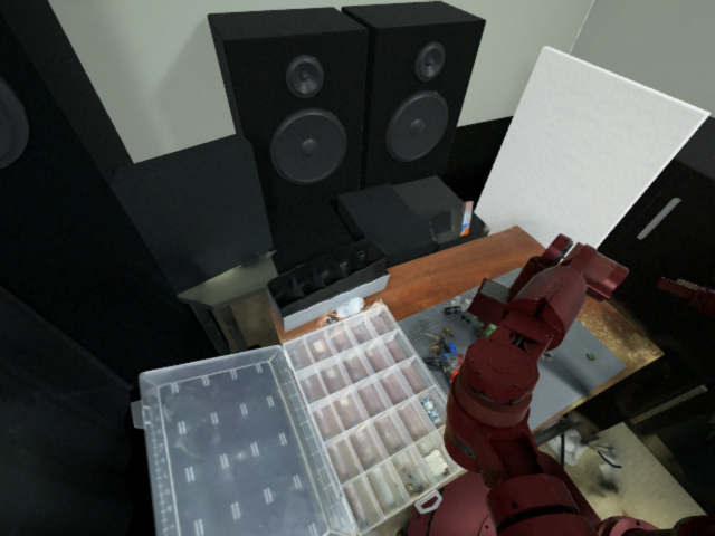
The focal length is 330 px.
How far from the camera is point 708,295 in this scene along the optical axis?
2.091 ft

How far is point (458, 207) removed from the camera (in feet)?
3.783

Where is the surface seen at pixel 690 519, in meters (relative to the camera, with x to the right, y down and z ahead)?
(0.453, 0.342, 0.448)

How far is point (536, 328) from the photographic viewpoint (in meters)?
0.353

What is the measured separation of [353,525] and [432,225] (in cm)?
83.5

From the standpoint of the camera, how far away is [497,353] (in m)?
0.322

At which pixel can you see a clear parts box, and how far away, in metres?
[219,457], 0.492 metres

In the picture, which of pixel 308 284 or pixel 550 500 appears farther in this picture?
pixel 308 284

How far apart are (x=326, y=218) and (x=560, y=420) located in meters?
1.249

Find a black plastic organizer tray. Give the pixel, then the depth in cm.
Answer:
(320,285), 74.6 cm

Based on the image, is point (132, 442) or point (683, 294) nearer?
point (683, 294)

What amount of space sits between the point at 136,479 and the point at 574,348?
1.094 m

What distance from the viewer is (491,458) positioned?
0.947 feet

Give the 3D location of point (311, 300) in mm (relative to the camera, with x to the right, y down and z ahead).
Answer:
(-99, 71, 705)

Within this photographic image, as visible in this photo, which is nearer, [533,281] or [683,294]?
[533,281]

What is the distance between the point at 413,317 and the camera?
774 mm

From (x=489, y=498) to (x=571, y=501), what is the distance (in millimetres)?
58

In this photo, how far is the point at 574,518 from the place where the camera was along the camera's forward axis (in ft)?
0.758

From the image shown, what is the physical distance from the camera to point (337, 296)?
0.730 meters
